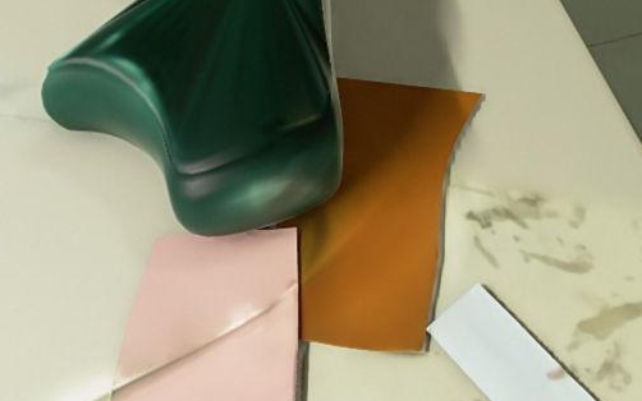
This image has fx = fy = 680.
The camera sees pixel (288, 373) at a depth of 12.0in.
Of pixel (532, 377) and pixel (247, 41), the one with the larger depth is pixel (247, 41).
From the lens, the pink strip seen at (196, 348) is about 12.4in away.
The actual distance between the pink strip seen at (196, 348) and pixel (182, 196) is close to 2.8in.
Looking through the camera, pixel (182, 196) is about 12.7in away.
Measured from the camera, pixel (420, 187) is 14.1in away.
